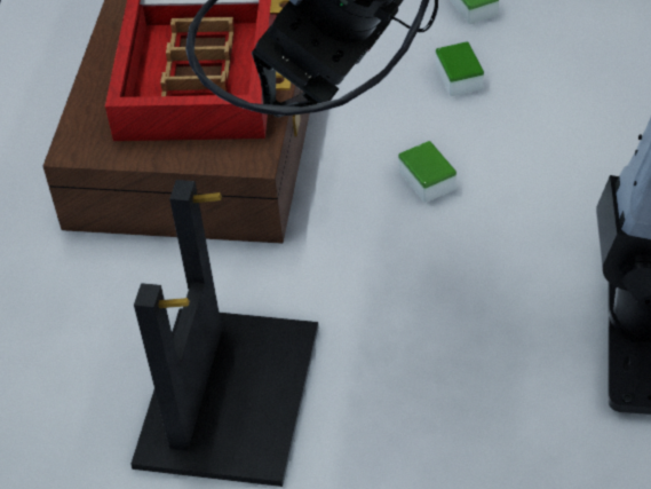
does the green mahjong tile at pixel 476,4 sit further than 3 metres away from the lens
Answer:
No
How far are the green mahjong tile at pixel 476,4 and the black stand at pixel 216,423 from each other, in meters? Reply in plain English.
Answer:
They're about 0.59 metres apart.
depth of the surface at 538,179
I need it in meters. Reply in plain English.
Answer:
Maybe 1.43 metres.
Guess how far the black stand at pixel 216,423 is from the lens. I need it in meters. Reply in plain English.
Answer:
It's roughly 1.25 metres from the lens.
Which is the more faraway one, the surface at 396,133 or the surface at 638,456? Reply in plain English.
Answer:
I think the surface at 396,133.
What's the as-the-crow-flies distance from the surface at 538,179 to the surface at 453,353, in meters? Reply in plain English.
Answer:
roughly 0.23 metres
